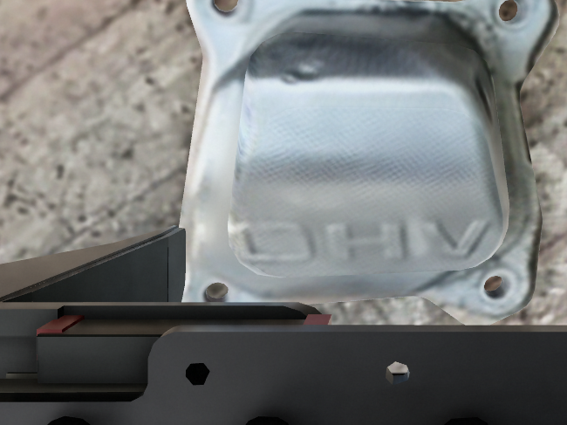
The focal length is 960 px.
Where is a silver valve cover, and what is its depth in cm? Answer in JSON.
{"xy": [313, 140], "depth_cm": 23.4}
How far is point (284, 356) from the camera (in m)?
0.096
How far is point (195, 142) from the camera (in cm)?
25.2
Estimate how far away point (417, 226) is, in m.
0.246
